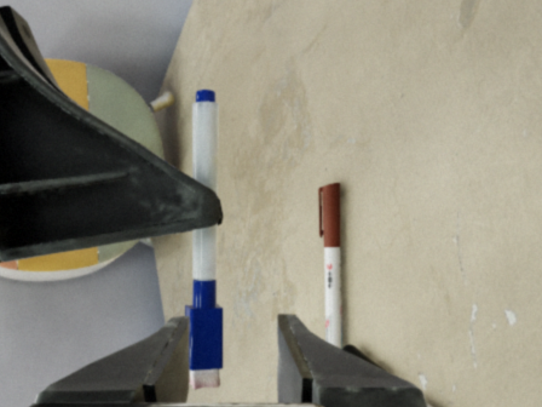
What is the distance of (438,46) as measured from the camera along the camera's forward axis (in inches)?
13.06

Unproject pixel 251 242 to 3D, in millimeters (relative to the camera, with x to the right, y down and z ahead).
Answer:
(-17, 33, 531)

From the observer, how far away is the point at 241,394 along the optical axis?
0.540 m

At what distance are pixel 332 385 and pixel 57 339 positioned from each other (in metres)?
0.683

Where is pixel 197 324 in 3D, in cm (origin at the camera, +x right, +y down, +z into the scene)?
(-2.7, 4.4, 22.9)

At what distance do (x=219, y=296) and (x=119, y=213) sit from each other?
1.236 ft

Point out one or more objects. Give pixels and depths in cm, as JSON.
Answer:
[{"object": "short white pen", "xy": [206, 103], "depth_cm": 23.2}, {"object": "brown pen cap", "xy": [330, 200], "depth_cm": 40.2}]

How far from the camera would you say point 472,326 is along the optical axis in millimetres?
305

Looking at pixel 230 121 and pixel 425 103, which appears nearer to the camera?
pixel 425 103

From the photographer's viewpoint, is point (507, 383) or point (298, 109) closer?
point (507, 383)

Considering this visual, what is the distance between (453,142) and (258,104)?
23.5 centimetres

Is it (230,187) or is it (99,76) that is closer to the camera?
(230,187)

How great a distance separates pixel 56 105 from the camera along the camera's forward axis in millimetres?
222

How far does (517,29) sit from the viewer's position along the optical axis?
286mm

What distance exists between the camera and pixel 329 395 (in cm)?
12.4

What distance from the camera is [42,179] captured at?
22.1 centimetres

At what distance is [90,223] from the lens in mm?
222

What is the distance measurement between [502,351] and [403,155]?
0.119 meters
